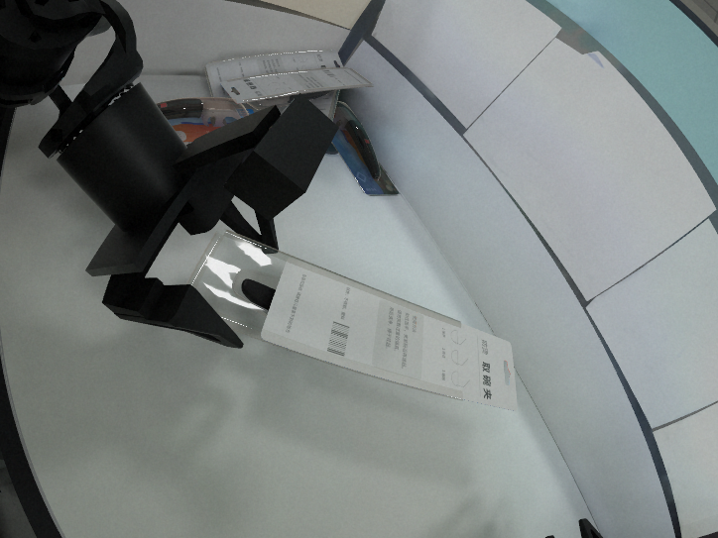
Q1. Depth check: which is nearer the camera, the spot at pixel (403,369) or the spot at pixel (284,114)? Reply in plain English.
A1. The spot at pixel (284,114).

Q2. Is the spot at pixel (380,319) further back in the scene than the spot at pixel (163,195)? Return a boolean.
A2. True

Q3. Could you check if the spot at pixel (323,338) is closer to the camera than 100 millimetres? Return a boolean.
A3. False

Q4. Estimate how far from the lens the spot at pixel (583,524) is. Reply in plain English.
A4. It's roughly 190 millimetres from the lens.

